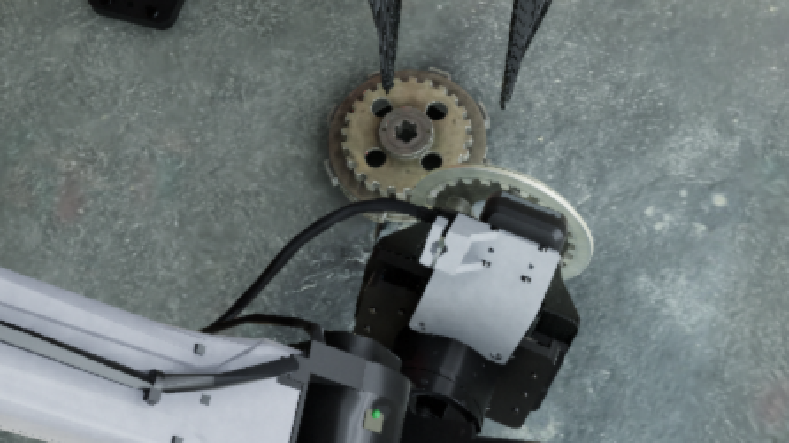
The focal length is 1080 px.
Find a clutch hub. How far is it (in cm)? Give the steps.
Location: (390, 176)
Endpoints: (348, 167), (457, 100)
Size in pixels = √((457 − 348)² + (167 − 100)²) = 128 px
Actual size ≈ 8.9 cm
Depth = focal length × actual size / size in pixels = 1080 × 8.9 / 128 = 75.1 cm
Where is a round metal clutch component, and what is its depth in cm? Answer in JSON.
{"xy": [333, 142], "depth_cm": 75.6}
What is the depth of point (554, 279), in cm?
58.6
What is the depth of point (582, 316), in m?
0.716
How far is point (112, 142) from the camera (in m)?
0.792
